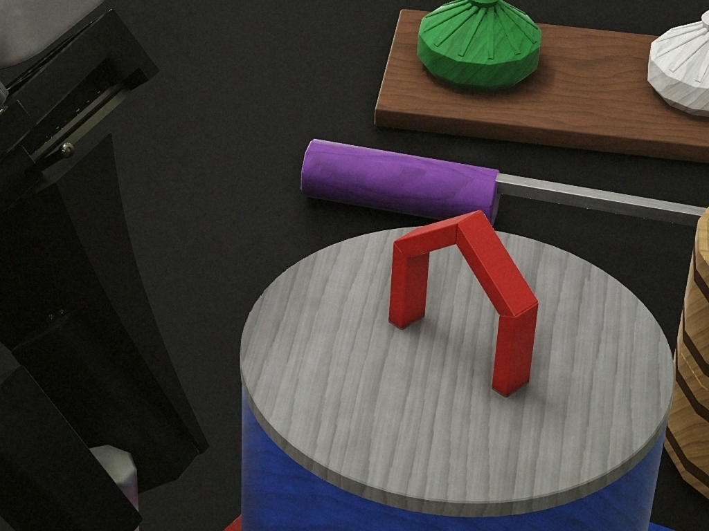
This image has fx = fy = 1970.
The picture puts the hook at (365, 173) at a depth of 65.0 centimetres.
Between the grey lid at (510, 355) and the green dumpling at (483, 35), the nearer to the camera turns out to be the grey lid.
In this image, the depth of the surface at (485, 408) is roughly 37.6 centimetres.
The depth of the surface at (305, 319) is 39.6 centimetres.
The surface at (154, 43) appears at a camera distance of 74.3 centimetres.
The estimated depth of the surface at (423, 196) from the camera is 64.6 centimetres.
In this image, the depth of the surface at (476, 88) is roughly 70.5 centimetres.
